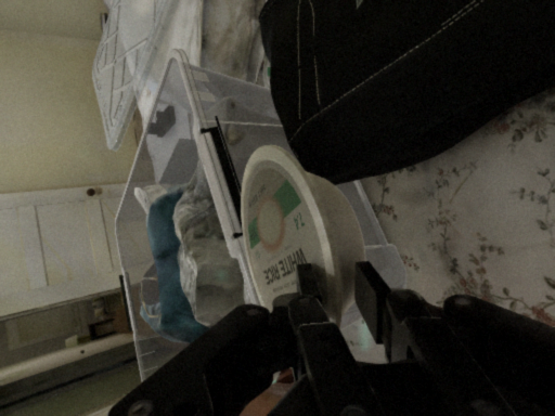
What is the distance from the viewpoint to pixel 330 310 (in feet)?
0.512

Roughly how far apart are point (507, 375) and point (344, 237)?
8.0cm

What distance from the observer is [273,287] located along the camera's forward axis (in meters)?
0.221

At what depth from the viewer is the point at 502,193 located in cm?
35.1

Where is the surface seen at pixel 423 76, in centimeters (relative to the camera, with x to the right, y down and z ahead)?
(11.5, -10.4, 27.4)

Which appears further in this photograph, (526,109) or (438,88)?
(526,109)

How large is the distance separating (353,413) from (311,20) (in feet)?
1.390

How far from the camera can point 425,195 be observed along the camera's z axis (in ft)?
1.441

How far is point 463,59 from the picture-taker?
0.836ft

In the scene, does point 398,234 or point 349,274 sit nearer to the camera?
point 349,274

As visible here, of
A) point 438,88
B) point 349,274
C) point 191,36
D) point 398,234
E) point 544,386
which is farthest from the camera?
point 191,36

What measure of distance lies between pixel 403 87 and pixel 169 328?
48.1cm

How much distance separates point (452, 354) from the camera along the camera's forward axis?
0.086 m

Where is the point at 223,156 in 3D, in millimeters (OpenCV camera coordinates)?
(-55, -53, 355)

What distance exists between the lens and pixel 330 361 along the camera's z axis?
8.7 centimetres

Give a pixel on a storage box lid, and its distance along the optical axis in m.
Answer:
[120,88], 0.741 m

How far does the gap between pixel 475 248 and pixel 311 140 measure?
0.220m

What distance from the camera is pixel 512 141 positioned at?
1.104ft
